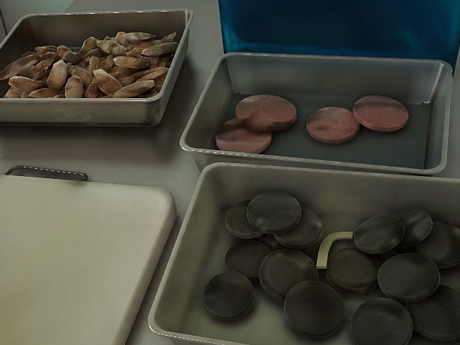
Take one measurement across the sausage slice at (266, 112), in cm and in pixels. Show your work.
Actual size: about 7.0 cm
Edges: (235, 112), (296, 112)
Apparent size = 296 - 235 = 61 px
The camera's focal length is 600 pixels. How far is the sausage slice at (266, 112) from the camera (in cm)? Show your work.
Distance = focal length * actual size / apparent size = 600 * 7.0 / 61 = 68.9 cm
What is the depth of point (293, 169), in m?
0.567
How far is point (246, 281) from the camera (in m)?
0.530
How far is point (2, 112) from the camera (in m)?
0.735
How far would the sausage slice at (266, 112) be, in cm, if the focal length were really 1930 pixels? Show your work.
Distance = focal length * actual size / apparent size = 1930 * 7.0 / 61 = 221.5 cm
